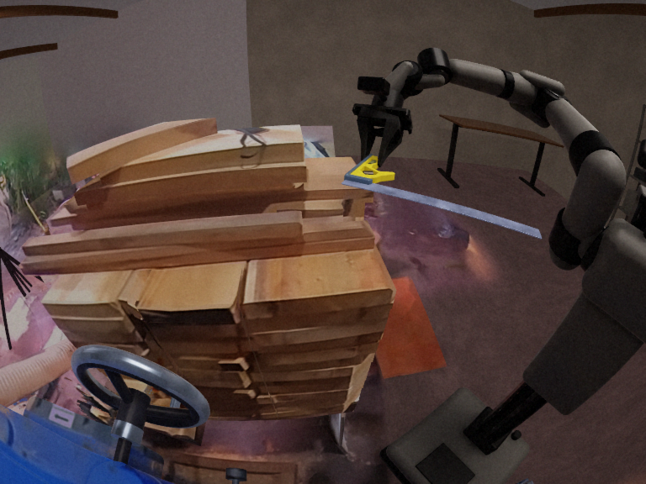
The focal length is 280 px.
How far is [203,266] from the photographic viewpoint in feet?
1.455

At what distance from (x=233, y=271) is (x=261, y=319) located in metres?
0.090

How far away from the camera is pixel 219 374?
1.623 feet

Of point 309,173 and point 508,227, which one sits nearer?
point 508,227

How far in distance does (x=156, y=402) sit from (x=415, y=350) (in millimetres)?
1274

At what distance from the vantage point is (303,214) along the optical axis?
1.594ft

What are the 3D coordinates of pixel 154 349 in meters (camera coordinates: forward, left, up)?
(0.457, 0.331, -0.212)

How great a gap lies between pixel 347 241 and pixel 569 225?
15.22 inches

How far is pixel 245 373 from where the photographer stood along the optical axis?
498 millimetres

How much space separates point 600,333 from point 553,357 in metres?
0.124

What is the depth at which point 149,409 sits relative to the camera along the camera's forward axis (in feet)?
0.865

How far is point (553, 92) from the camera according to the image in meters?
0.386

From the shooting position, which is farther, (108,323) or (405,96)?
(405,96)

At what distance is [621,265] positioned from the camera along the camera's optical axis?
246 mm

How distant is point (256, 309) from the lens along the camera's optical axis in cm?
39.1

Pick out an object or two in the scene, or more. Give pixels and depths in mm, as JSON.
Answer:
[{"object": "wooden board", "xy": [287, 146], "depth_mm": 430}, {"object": "wide board", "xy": [321, 172], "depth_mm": 584}]

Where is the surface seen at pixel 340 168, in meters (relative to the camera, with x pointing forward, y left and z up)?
(0.607, -0.038, 0.162)

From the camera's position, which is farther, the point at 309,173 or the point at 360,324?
the point at 309,173
